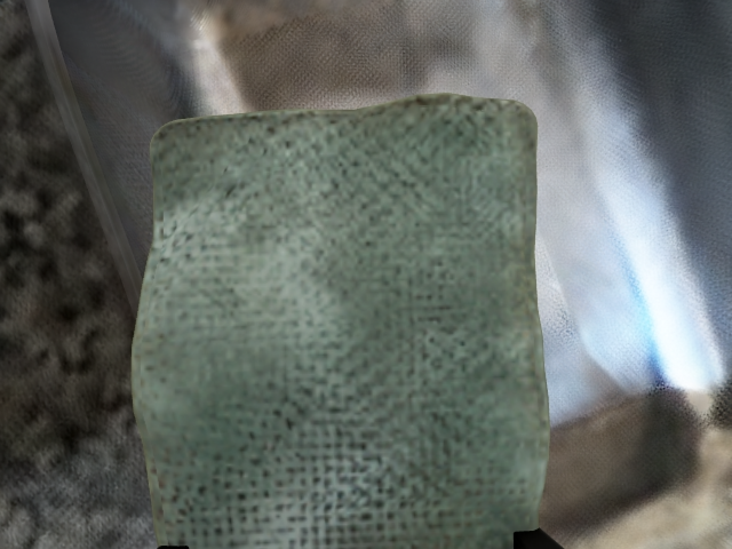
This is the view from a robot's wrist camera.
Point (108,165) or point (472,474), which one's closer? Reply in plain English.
Pretty sure it's point (472,474).
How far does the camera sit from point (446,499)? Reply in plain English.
It's about 8.5 cm away.
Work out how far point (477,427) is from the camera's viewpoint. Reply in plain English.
Estimated at 8.5 cm.
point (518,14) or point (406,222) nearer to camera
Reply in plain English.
Point (406,222) is closer.
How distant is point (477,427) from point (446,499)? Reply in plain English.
Roughly 1.3 cm in a straight line.
